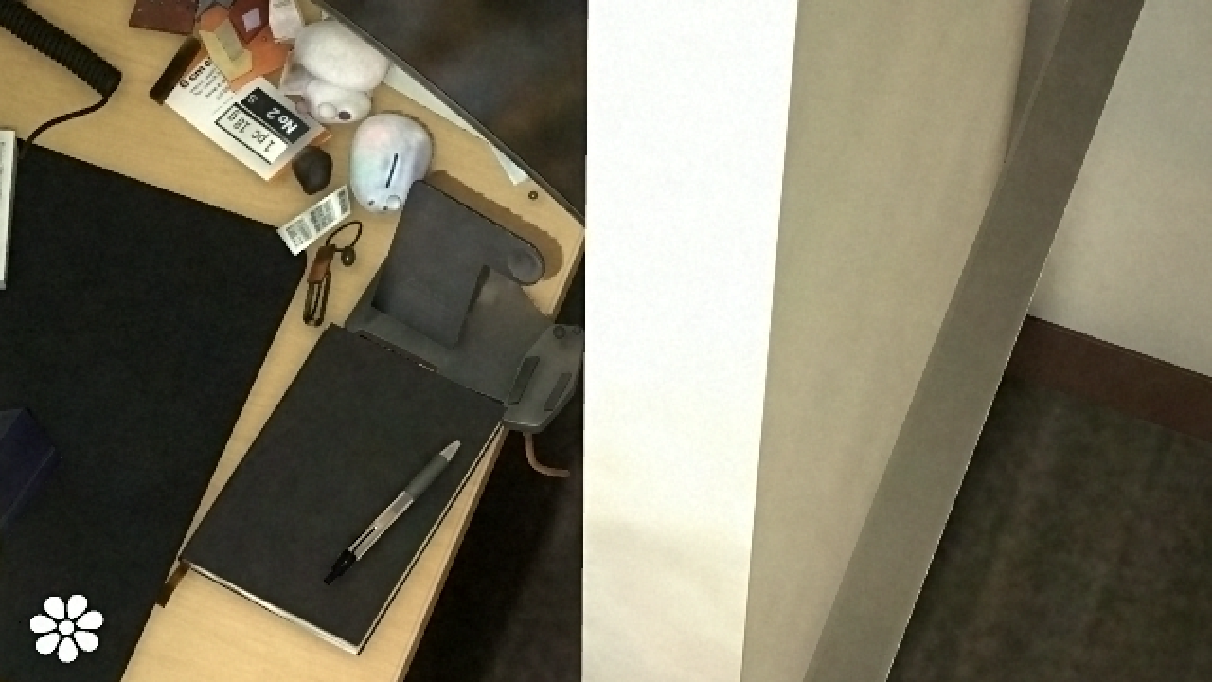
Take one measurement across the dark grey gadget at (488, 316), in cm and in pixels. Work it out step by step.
Physical span ≈ 16.2 cm
Edges: (388, 254), (579, 373)
Apparent span = √((579 - 388)² + (373 - 254)²) = 225 px
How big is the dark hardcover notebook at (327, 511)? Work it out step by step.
Physical span ≈ 21.8 cm
Edges: (266, 609), (419, 364)
Apparent span = √((419 - 266)² + (609 - 364)²) = 289 px
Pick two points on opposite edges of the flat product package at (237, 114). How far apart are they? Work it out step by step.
Physical span ≈ 6.3 cm
Edges: (217, 143), (264, 77)
Apparent span = √((264 - 217)² + (143 - 77)²) = 81 px
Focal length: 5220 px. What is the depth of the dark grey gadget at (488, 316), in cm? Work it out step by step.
Distance = focal length × physical span / apparent span = 5220 × 16.2 / 225 = 375.8 cm
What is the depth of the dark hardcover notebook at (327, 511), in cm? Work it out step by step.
Distance = focal length × physical span / apparent span = 5220 × 21.8 / 289 = 393.8 cm
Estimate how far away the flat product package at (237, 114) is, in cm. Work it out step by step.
Distance = focal length × physical span / apparent span = 5220 × 6.3 / 81 = 406.0 cm
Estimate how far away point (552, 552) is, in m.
4.53
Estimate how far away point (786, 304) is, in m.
3.13
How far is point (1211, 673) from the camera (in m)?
4.48
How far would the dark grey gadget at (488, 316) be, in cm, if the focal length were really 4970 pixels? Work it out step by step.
Distance = focal length × physical span / apparent span = 4970 × 16.2 / 225 = 357.8 cm
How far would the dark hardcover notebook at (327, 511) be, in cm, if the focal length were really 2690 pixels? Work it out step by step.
Distance = focal length × physical span / apparent span = 2690 × 21.8 / 289 = 202.9 cm
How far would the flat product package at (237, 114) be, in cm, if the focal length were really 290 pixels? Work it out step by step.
Distance = focal length × physical span / apparent span = 290 × 6.3 / 81 = 22.6 cm
